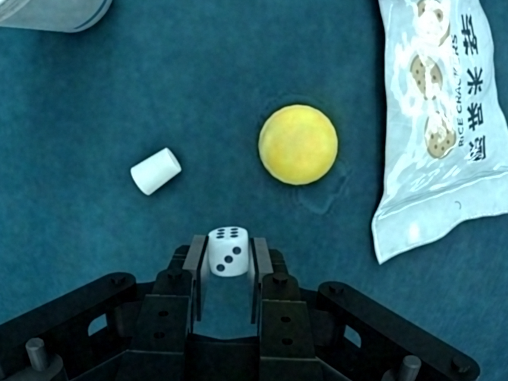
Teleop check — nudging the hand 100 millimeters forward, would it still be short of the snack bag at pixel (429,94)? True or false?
false
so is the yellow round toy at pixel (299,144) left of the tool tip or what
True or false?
false
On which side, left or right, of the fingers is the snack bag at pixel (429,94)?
right
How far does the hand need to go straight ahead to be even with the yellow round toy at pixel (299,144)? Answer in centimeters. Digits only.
4.9
